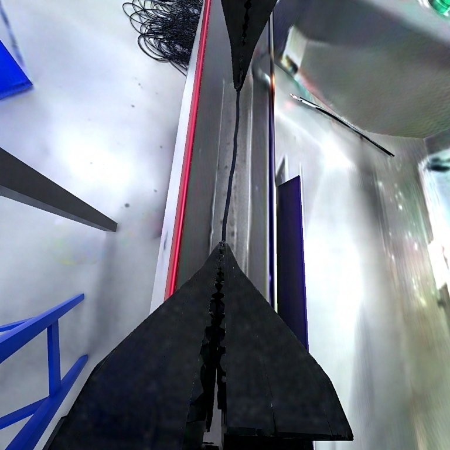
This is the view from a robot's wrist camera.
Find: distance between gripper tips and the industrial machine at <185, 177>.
0.089 metres

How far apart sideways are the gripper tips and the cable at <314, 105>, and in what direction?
right 0.103 metres

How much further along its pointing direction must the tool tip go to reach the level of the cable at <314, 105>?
0.147 metres

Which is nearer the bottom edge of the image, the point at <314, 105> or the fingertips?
the fingertips

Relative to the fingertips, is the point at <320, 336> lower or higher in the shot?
lower

